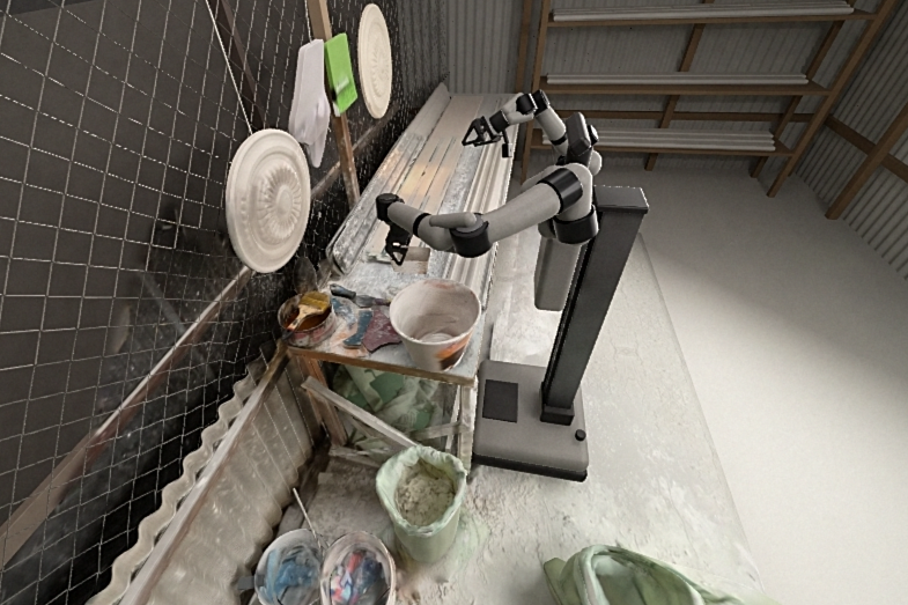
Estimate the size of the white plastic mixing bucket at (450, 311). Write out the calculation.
Actual span ≈ 26.0 cm
Opposite edges: (412, 358), (449, 279)
Span in pixels = √((449 - 412)² + (358 - 279)²) = 87 px
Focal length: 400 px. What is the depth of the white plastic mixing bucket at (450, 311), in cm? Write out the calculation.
Distance from the camera = focal length × actual span / span in pixels = 400 × 26.0 / 87 = 119.5 cm
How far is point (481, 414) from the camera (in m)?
1.731
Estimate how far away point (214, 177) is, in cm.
127.9
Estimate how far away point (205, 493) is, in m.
1.059
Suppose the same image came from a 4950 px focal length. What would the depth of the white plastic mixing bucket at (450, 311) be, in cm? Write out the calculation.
Distance from the camera = focal length × actual span / span in pixels = 4950 × 26.0 / 87 = 1479.3 cm
